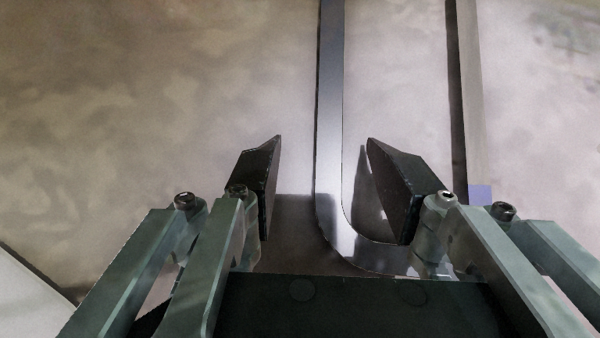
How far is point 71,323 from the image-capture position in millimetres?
36

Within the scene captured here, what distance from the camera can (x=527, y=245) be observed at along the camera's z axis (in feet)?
0.18

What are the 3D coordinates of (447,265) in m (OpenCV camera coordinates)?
(0.067, 0.044, 0.122)

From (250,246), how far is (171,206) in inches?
0.92

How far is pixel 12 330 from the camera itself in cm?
9.7

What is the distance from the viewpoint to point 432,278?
0.07 meters

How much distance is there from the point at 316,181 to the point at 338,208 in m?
0.02

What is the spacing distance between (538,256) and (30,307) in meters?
0.17

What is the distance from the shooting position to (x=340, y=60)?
142 mm

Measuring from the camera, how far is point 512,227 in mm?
61

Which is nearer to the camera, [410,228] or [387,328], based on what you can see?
[387,328]

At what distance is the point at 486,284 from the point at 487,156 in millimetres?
102

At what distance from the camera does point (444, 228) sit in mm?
66

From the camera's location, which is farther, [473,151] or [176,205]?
[473,151]

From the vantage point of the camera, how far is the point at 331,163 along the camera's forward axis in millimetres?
132

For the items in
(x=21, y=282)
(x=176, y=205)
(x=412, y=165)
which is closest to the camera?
(x=176, y=205)

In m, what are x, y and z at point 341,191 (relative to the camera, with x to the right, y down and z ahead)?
(0.020, 0.011, 0.130)
